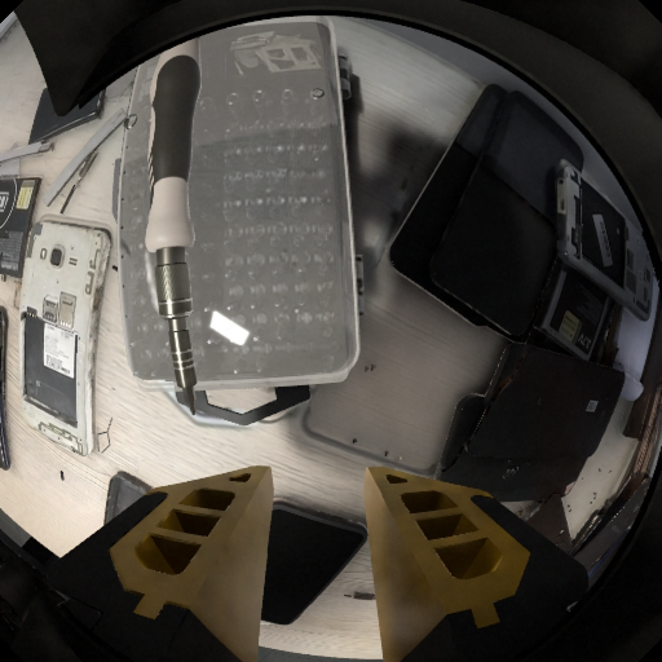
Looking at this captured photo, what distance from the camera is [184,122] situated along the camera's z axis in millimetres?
77

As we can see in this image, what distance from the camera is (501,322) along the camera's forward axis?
0.151 meters

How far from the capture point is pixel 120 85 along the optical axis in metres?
0.123

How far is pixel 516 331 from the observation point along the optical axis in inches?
6.02

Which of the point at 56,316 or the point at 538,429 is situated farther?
the point at 538,429

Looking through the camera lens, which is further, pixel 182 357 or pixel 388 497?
pixel 182 357

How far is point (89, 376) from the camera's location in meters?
0.147

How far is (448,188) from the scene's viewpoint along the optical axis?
0.478 feet

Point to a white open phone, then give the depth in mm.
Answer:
(67, 312), 137 mm

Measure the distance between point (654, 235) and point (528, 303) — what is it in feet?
0.565

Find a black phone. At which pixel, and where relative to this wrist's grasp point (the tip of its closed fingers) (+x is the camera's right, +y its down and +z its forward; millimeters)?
[519, 185], offset (111, -129, 52)

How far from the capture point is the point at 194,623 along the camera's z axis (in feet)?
0.086

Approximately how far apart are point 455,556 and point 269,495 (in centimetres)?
5.8

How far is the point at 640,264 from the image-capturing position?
146 millimetres

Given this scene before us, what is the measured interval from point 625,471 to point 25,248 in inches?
22.29

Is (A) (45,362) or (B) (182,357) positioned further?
(A) (45,362)

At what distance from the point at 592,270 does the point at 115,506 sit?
1.183 feet

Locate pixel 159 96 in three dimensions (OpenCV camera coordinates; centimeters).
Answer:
(-5.6, -7.7, 7.1)

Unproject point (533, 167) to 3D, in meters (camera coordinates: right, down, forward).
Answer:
(0.120, -0.097, 0.140)
